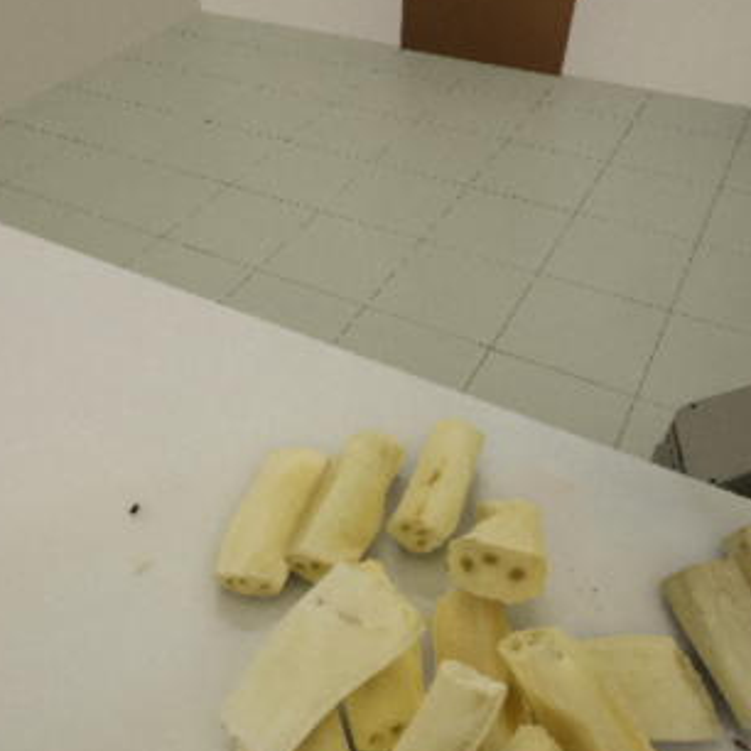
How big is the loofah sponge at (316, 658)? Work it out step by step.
True size ≈ 14.8 cm
Edges: (234, 736), (395, 584)
Size in pixels = √((395 − 234)² + (736 − 584)²) = 221 px
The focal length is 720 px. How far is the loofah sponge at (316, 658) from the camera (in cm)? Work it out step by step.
Distance from the camera = focal length × true size ÷ size in pixels = 720 × 14.8 ÷ 221 = 48.2 cm
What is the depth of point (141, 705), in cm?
57.3
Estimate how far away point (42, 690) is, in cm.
58.5
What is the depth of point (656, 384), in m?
1.93
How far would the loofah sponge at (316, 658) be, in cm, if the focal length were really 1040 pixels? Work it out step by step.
Distance from the camera = focal length × true size ÷ size in pixels = 1040 × 14.8 ÷ 221 = 69.6 cm
